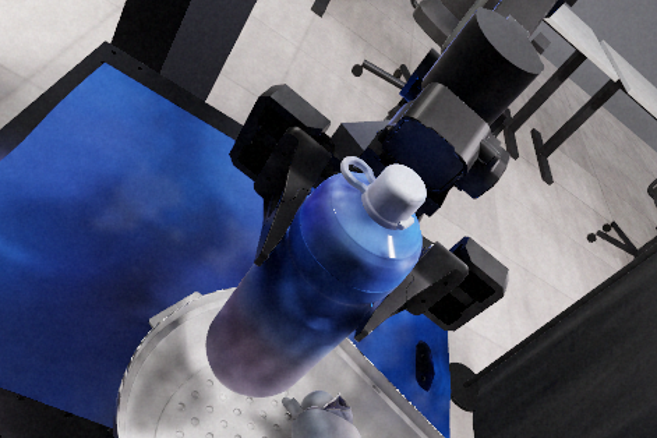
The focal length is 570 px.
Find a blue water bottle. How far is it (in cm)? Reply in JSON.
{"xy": [255, 355], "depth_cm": 35.0}
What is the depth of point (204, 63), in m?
1.108
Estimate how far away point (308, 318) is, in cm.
31.9
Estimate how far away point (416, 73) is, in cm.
42.9
